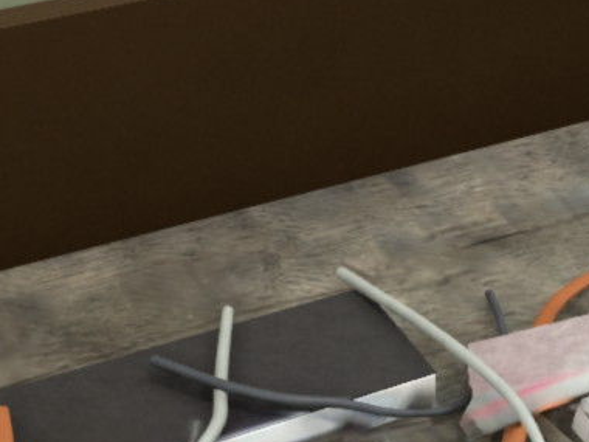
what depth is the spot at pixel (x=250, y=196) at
28.6 inches
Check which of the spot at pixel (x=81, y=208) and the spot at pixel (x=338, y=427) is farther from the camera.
the spot at pixel (x=81, y=208)
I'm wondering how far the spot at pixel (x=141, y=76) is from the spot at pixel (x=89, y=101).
1.0 inches
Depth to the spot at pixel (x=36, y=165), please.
26.5 inches
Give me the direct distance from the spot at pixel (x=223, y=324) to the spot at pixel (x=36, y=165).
4.8 inches
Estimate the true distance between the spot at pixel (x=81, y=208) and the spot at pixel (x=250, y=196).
3.1 inches
